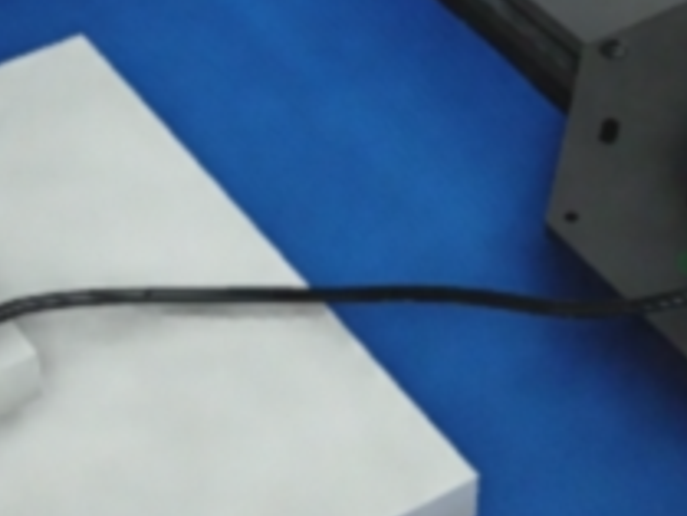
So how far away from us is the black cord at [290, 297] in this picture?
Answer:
51.5 centimeters.
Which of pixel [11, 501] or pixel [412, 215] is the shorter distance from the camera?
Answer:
Pixel [11, 501].
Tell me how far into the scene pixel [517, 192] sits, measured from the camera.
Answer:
57.3 centimeters.
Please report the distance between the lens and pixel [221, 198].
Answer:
55.1 centimeters.
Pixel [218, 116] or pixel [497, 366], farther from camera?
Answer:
Pixel [218, 116].
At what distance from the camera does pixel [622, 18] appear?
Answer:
64.4 centimeters.
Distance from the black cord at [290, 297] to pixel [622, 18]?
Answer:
19.3 centimeters.
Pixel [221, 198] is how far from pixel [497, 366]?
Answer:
9.5 centimeters.
